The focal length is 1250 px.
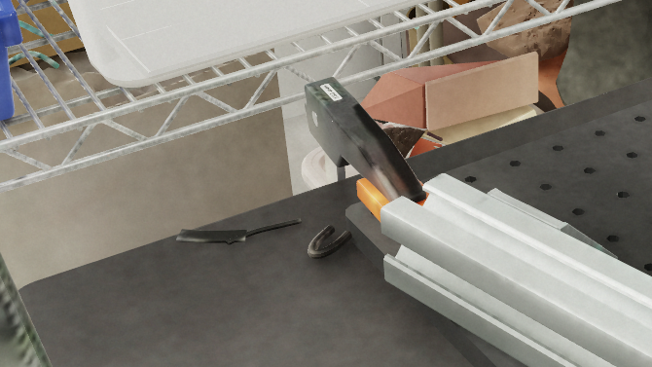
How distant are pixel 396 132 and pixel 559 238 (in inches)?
35.42

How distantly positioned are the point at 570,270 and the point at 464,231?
0.044m

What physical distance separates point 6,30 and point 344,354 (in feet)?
1.149

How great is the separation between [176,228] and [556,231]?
4.503ft

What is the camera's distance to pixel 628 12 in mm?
1426

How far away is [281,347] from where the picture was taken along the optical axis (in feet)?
1.704

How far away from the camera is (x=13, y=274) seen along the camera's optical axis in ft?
5.583

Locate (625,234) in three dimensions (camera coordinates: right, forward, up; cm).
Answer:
(13.1, 54.6, -2.2)

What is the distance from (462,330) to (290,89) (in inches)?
68.26

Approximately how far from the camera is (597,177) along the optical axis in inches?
23.07

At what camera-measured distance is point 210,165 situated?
1.810 meters

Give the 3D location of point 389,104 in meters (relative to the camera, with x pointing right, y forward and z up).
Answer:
(0.072, 1.420, 0.089)

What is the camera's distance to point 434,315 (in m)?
0.519

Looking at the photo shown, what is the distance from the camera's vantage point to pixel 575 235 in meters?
0.496

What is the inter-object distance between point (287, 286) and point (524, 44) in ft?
3.477

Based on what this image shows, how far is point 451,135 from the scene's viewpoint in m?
1.371

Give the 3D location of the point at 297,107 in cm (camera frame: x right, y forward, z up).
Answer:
(-5.1, 223.8, 13.5)

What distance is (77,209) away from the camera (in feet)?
5.631
